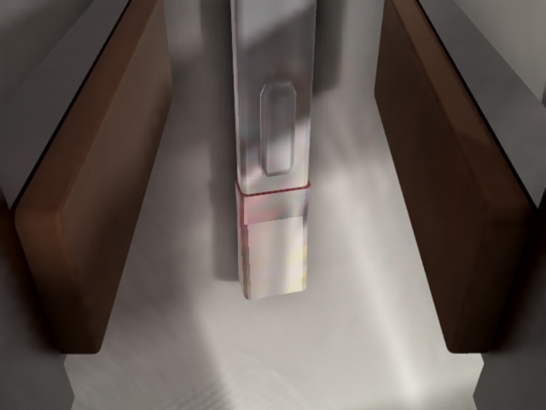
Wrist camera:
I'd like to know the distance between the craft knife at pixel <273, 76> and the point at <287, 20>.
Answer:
9 mm
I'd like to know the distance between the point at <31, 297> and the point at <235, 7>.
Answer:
55 mm
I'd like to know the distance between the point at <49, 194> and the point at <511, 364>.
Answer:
35 mm
